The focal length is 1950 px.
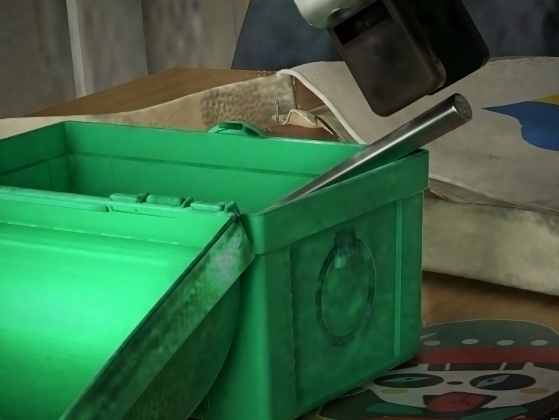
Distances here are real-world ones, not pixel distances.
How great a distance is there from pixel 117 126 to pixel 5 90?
64.54 inches

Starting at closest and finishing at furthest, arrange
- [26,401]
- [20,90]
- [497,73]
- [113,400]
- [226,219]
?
[113,400], [226,219], [26,401], [497,73], [20,90]

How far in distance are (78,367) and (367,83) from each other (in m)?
0.106

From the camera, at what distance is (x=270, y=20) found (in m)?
1.188

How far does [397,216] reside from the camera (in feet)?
1.729

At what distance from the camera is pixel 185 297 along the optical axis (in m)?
0.461

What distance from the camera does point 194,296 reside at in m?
0.463

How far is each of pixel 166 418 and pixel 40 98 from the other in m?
1.811

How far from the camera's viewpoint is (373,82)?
508 millimetres

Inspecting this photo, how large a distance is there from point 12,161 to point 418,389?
0.155m

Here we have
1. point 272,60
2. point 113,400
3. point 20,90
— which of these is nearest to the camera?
point 113,400

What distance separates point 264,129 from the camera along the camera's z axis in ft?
2.868

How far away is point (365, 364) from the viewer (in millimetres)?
527

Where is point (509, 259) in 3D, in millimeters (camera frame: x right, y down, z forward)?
(71, 15, 601)

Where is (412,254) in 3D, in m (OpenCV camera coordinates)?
(0.036, 0.012, 0.534)

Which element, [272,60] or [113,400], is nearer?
[113,400]

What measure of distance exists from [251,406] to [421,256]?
0.238ft

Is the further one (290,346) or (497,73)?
(497,73)

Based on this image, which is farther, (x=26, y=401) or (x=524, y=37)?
(x=524, y=37)

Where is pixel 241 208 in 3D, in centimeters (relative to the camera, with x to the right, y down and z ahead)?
(-1.1, -0.1, 57.4)

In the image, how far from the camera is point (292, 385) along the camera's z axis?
50.0 cm

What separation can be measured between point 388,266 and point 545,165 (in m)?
0.206

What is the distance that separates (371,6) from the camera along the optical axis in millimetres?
509
